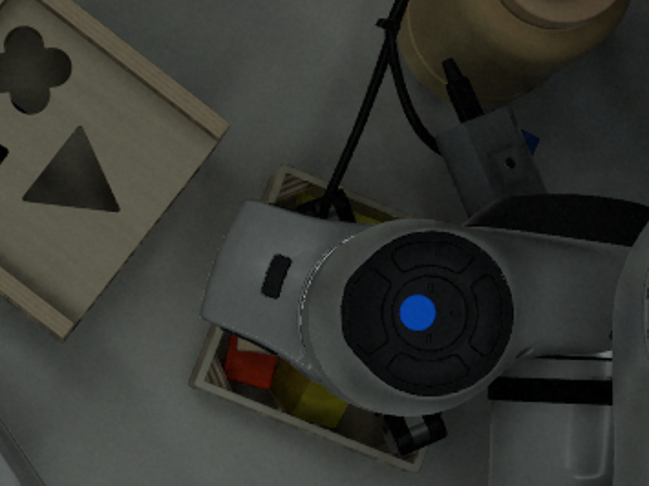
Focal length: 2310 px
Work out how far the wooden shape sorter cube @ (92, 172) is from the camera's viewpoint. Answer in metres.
~1.30 m.
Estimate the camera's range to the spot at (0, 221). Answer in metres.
~1.17 m.
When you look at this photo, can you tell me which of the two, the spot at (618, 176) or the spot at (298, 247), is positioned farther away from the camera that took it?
The spot at (618, 176).
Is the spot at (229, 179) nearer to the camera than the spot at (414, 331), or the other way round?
The spot at (414, 331).
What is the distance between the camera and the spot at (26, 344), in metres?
~1.30 m.
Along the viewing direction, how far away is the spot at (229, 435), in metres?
~1.31 m.
